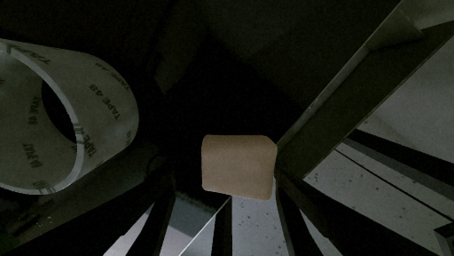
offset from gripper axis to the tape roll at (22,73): Left by 13.0 cm, then up by 6.1 cm.
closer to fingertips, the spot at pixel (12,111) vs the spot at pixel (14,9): The spot at pixel (12,111).
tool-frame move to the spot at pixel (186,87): Left by 2.8 cm, then up by 5.1 cm, then forward by 3.4 cm.
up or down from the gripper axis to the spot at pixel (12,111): Up.
